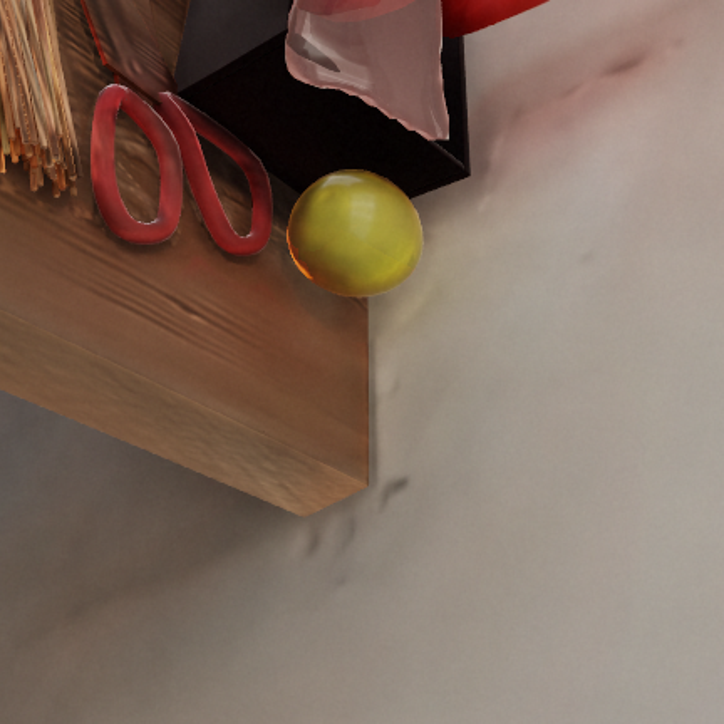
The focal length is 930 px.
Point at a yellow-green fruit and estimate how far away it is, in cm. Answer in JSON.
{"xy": [352, 238], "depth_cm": 41.4}
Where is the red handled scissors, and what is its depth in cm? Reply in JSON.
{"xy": [166, 134], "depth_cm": 39.8}
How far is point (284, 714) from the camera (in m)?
0.406
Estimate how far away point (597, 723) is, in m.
0.308
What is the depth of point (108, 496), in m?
0.590
